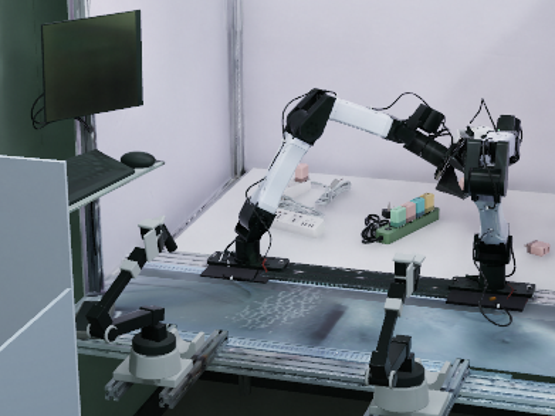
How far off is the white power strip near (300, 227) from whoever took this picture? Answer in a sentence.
The depth of the white power strip near (300, 227) is 4.31 meters.
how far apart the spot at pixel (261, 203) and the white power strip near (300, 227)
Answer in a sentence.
The distance separating the spot at pixel (261, 203) and the white power strip near (300, 227) is roughly 0.29 meters.
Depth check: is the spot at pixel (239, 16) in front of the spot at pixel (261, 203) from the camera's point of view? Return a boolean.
false
